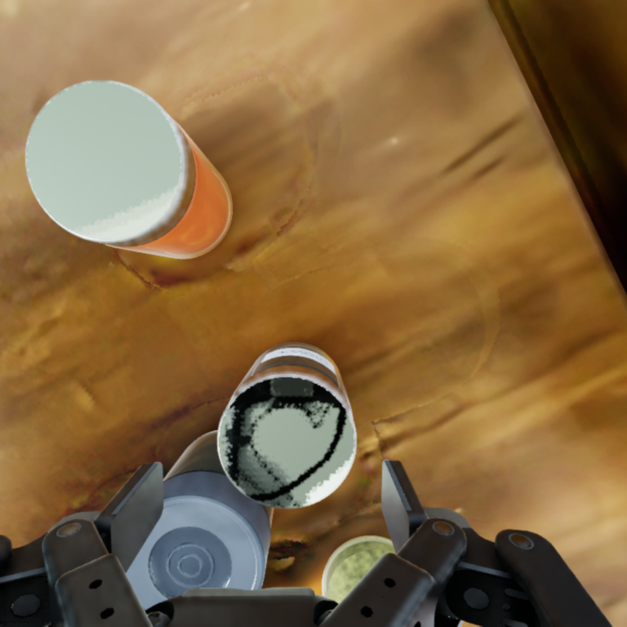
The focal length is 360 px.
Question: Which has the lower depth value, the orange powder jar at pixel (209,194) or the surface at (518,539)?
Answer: surface at (518,539)

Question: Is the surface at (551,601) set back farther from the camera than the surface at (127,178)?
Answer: no

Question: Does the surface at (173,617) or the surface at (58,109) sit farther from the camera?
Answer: surface at (58,109)

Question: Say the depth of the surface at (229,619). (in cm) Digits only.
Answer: 7.5

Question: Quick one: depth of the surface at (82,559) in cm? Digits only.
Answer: 8.7

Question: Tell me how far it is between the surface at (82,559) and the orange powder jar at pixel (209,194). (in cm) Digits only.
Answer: 17.1

